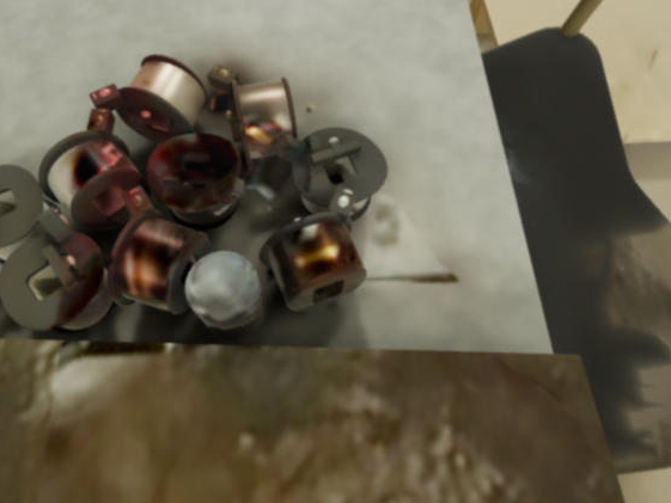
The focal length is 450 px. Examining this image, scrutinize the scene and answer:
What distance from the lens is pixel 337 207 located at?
0.149 metres

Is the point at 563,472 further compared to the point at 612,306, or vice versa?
the point at 612,306

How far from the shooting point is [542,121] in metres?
0.522

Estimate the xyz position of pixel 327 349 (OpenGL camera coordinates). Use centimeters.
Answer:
(-0.3, -2.9, -13.6)

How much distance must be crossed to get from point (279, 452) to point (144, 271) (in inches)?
2.68

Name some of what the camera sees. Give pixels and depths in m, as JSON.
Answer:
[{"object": "wire coil", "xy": [63, 271], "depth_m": 0.141}]

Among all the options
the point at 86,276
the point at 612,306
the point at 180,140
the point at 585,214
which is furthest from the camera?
the point at 585,214

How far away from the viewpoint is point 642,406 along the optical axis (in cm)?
40.9

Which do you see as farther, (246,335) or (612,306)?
(612,306)

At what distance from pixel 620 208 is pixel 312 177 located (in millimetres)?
436

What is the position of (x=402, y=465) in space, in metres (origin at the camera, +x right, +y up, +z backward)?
(0.018, -0.058, -0.125)

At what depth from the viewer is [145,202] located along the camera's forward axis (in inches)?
5.73

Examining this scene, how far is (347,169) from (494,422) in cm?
10.1

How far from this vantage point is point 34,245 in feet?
0.485

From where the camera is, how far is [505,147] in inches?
19.87

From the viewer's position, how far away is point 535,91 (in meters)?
0.539

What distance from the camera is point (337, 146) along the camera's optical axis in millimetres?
166

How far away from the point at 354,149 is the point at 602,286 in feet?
1.242
